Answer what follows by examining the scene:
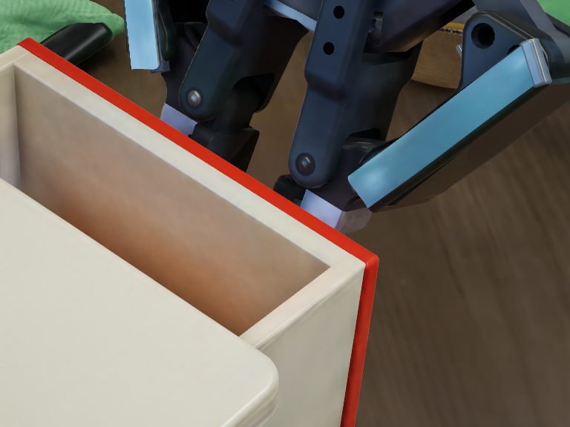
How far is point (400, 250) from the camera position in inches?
19.93

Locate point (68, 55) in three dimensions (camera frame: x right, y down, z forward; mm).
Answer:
(-72, -52, 553)

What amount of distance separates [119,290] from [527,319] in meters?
0.19

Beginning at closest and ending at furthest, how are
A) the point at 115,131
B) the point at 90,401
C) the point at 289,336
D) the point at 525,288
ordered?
the point at 90,401 < the point at 289,336 < the point at 115,131 < the point at 525,288

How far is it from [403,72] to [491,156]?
0.101 feet

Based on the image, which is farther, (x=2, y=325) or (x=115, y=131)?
(x=115, y=131)

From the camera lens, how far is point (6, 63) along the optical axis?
409 millimetres

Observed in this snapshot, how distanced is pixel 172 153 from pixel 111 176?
24mm

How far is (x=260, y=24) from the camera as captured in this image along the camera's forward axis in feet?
1.34

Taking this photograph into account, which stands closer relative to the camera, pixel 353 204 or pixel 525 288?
pixel 353 204

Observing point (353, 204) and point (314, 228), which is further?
point (353, 204)

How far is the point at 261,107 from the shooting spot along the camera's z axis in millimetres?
436

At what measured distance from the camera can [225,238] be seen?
38.5 centimetres

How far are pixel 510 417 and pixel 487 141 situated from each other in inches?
4.20

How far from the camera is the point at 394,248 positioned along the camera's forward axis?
50.7 cm

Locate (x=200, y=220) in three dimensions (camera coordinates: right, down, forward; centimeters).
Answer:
(-2.0, 0.2, 38.9)

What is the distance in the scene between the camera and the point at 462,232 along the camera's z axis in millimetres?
513

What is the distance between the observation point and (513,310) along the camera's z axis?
490mm

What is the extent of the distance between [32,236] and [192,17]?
0.12 meters

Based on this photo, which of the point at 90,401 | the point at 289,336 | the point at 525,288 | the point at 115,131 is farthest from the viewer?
the point at 525,288

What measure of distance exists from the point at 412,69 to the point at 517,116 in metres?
0.04

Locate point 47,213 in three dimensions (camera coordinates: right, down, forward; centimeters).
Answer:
(-5.0, 0.0, 35.1)

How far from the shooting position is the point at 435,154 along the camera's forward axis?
380 millimetres
